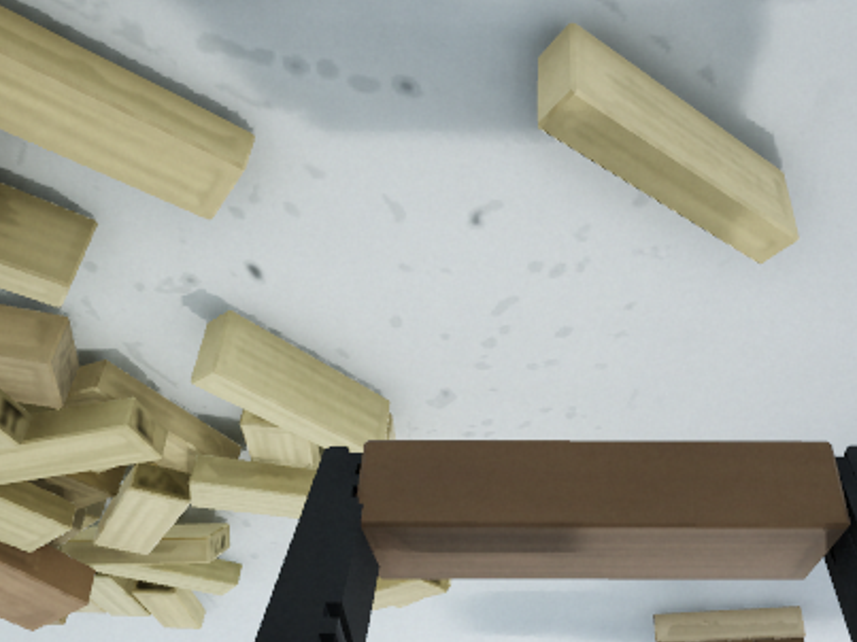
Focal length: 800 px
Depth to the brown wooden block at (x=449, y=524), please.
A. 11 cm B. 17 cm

A

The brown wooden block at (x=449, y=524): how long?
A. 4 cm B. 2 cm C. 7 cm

C

